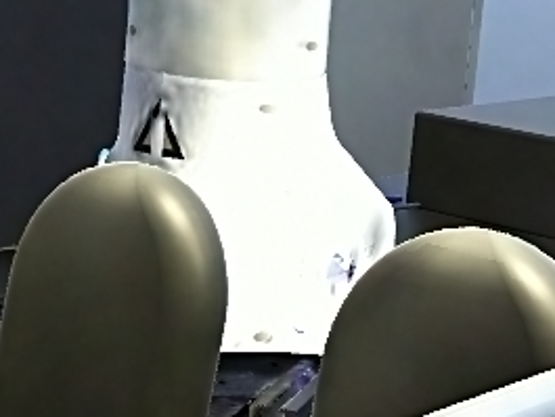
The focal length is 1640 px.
Prompt: How much farther into the scene does point <47, 110> lie than the black dish rack at <99, 288>? I need it in centimeters. Digits only.
Response: 197.0

Prompt: How much farther into the scene does point <65, 57> lie than point <241, 156>? I need it in centimeters. Digits only.
Response: 129.7

Prompt: How much farther into the scene does point <327, 195> lie than point <55, 407>? I need it in centimeters. Digits only.
Response: 68.6

Prompt: How much farther into the scene does point <313, 40> lie than point <160, 323>? I need it in centimeters. Digits only.
Response: 69.5

Prompt: Estimate, in the real 3D scene, the distance from point <241, 156> to the black dish rack at <99, 288>. I need it in centimeters. Digits only.
Response: 67.8

